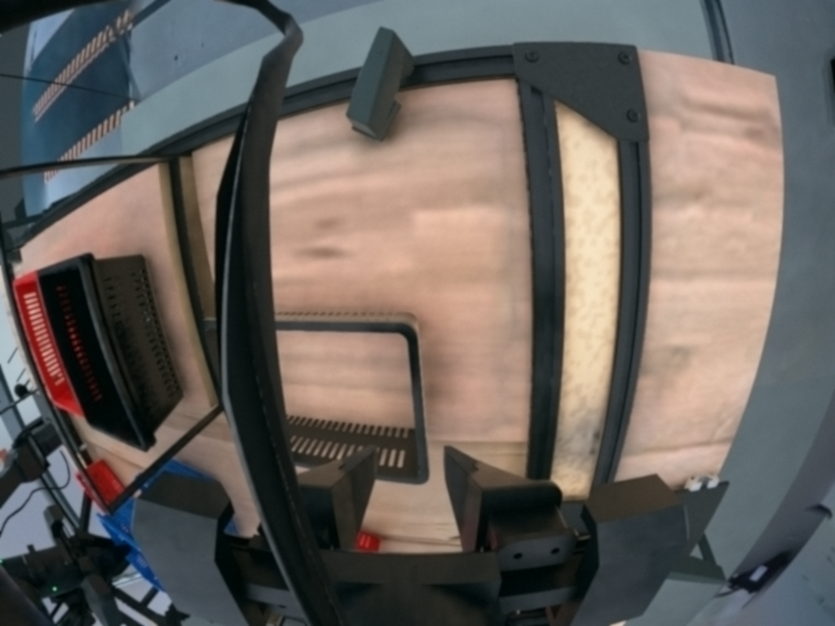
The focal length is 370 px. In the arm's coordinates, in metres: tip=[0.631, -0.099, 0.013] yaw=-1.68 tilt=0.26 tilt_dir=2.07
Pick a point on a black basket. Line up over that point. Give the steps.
Black basket: pixel (407, 475)
Spot straight below the gripper: (421, 419)
Gap right in the picture ≈ -0.010 m
Gap up in the picture ≈ -0.052 m
Picture right, in the arm's axes = (cos(yaw), sin(yaw)) = (cos(-1.68), sin(-1.68)) = (-0.109, -0.994)
Picture up, in the arm's axes = (-sin(yaw), cos(yaw)) = (0.994, -0.109)
Move = gap right * picture right + gap up * picture up = -0.010 * (-0.109, -0.994) + (-0.052) * (0.994, -0.109) = (-0.051, 0.016) m
Goal = tip + move = (0.631, -0.099) + (-0.051, 0.016) = (0.580, -0.083) m
Distance to move = sqrt((-0.051)^2 + 0.016^2) = 0.053 m
Lined up already (within 0.02 m)? 0.053 >= 0.02, so no
